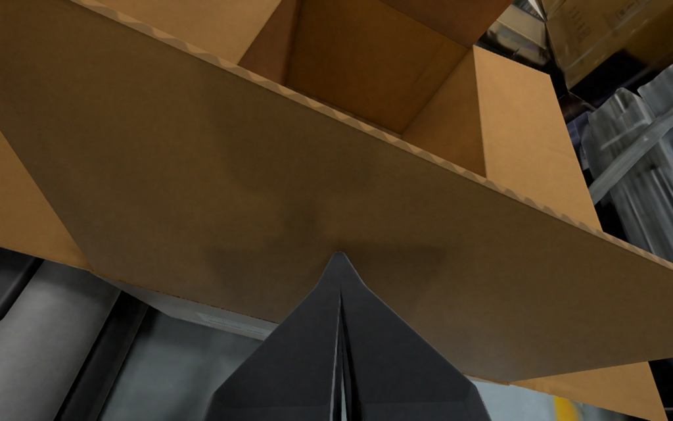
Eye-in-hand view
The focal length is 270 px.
Operator: Still short of point (186,260) after the jaws advance 0.007 m straight ahead?
Robot: Yes.
Operator: Is the gap between the fingertips and point (32,313) smaller than 0.2 m?
Robot: No.
Operator: What is the forward (approach-axis) distance from the jaw tips to point (578,185)?
Robot: 0.245 m.
Operator: left or right to line up w/ point (186,260)?
Robot: Left.
Operator: How much left-right adjustment before the fingers are lined up with point (578,185)?
Robot: 0.337 m to the right.
